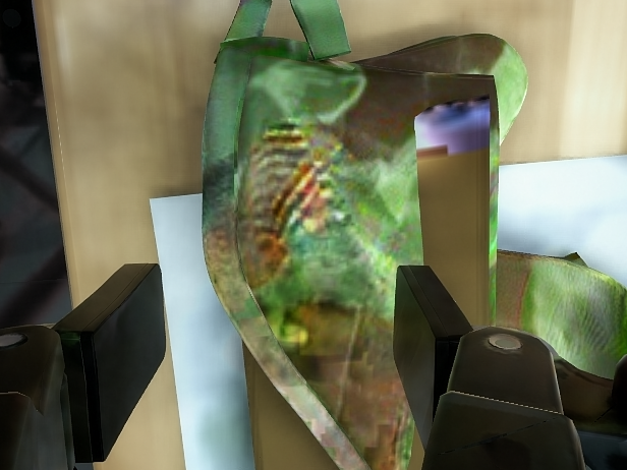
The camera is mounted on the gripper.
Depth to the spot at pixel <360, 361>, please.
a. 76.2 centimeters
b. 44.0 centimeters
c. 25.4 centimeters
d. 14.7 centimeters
d.
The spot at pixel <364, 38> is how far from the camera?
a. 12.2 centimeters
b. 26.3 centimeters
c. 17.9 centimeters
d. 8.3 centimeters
c.
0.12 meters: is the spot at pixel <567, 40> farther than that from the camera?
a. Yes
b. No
a.
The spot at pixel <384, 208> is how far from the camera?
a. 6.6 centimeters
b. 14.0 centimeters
b.
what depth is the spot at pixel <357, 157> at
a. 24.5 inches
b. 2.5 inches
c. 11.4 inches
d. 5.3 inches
d.
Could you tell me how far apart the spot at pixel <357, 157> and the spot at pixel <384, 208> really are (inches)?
0.6 inches
